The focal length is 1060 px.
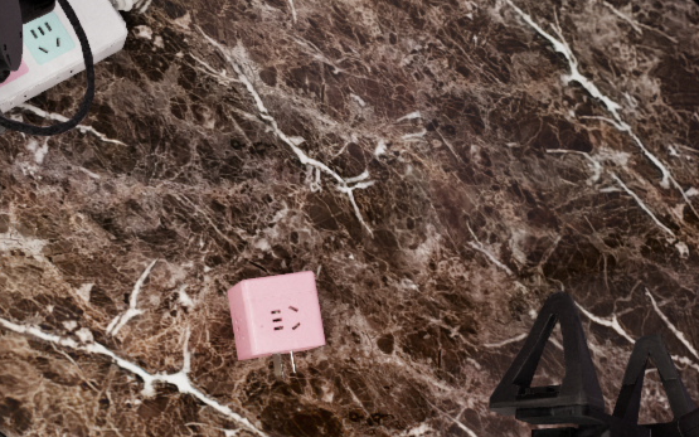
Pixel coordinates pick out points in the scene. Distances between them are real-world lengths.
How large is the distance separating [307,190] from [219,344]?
15.3 centimetres

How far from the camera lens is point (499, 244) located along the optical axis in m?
0.952

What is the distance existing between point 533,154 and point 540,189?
0.033 m

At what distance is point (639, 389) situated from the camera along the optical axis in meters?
0.707

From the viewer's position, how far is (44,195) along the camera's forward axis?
0.835 m

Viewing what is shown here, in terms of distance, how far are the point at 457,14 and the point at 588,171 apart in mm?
187

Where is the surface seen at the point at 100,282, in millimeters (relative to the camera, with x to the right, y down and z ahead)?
(-199, 51, 835)

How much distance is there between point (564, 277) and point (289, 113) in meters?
0.287

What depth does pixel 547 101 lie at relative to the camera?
99.7 centimetres

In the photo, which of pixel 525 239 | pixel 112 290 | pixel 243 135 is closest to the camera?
pixel 112 290

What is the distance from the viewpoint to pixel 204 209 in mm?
874

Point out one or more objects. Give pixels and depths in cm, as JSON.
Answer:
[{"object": "pink cube plug", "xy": [281, 299], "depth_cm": 81.7}]

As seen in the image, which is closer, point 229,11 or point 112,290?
point 112,290

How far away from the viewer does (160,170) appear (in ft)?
2.851

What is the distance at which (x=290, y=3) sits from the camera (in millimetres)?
936

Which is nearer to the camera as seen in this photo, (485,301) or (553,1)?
(485,301)

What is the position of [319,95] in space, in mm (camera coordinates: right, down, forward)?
(-27, -106, 927)

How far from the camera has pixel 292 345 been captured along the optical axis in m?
0.812
